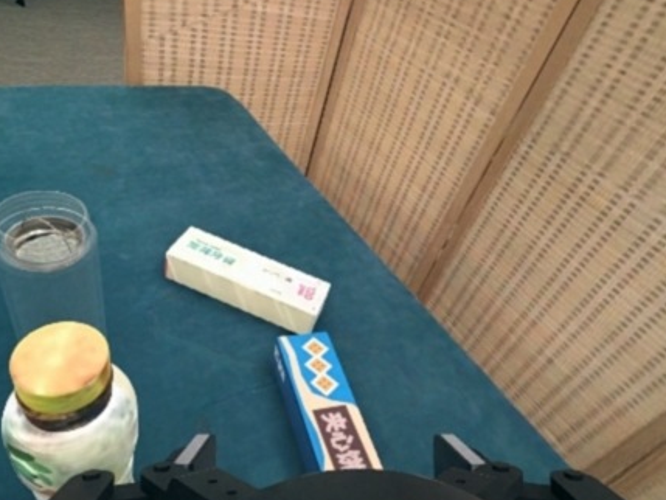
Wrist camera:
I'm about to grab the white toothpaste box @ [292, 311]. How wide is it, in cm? 6.8 centimeters.
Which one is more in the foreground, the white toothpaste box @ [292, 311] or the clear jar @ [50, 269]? The clear jar.
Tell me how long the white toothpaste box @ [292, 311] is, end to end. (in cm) 18.9 centimeters.
